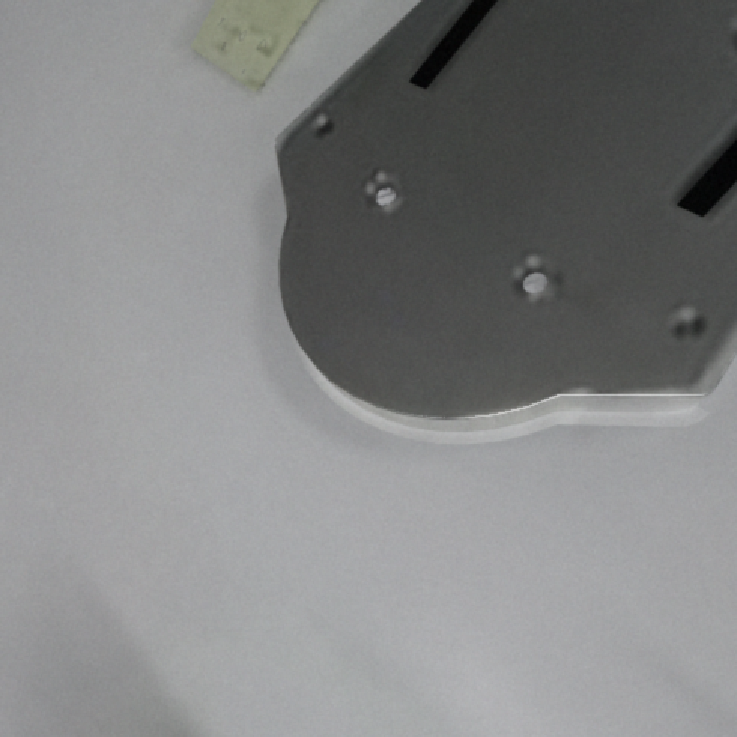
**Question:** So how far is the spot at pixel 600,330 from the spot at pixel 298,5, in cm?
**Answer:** Close to 22.5 cm.

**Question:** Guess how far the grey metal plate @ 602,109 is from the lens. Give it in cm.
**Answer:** Depth: 24.9 cm.

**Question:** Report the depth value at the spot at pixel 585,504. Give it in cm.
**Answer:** Close to 22.5 cm.

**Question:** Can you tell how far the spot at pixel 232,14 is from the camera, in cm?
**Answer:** The spot at pixel 232,14 sits about 33.3 cm away.

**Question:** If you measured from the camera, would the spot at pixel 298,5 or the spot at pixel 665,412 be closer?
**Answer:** The spot at pixel 665,412 is closest.

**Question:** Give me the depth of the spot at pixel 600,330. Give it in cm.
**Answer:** About 22.3 cm from the camera.

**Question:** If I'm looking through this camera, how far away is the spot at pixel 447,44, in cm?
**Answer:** The depth is 27.2 cm.

